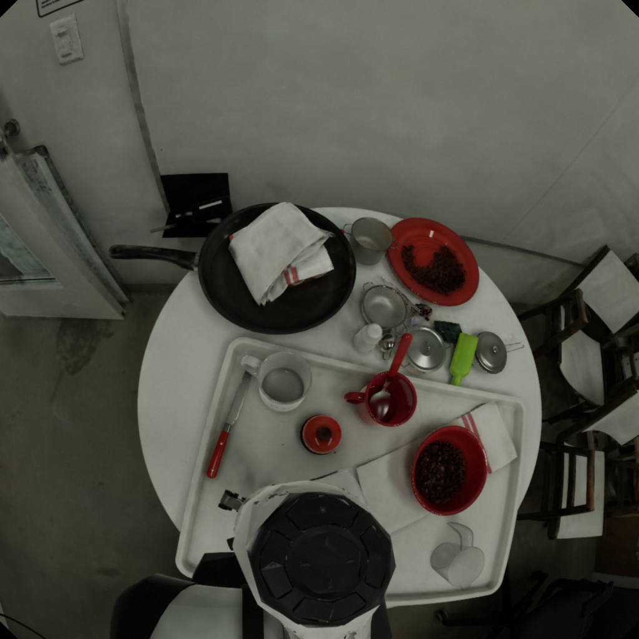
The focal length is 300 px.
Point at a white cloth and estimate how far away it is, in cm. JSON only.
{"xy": [271, 242], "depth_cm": 56.2}
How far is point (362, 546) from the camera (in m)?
0.11
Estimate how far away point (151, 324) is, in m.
1.26
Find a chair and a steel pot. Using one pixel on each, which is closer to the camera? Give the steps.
Chair: pixel (577, 488), depth: about 85.1 cm
Steel pot: pixel (376, 235), depth: about 68.2 cm
Comparison: 68.2 < 85.1
Closer to the camera: steel pot
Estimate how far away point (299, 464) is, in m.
0.47
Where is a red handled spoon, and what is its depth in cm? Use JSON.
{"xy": [380, 407], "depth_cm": 52.5}
